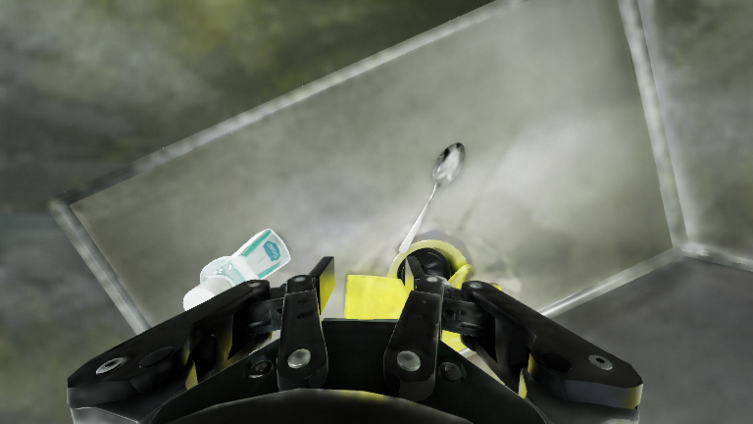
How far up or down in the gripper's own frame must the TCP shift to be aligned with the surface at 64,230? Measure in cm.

Up by 1.2 centimetres.

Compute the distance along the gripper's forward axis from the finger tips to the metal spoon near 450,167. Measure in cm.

Roughly 12.6 centimetres.

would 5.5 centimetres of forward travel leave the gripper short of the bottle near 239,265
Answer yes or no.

No.

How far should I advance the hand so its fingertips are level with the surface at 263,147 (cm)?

Roughly 11.4 centimetres.

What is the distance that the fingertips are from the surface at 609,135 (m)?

Roughly 0.364 metres.

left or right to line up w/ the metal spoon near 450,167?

Right.

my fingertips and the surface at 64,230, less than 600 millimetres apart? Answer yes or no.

Yes.

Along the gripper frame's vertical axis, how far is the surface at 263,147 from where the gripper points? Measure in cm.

Up by 10.4 centimetres.

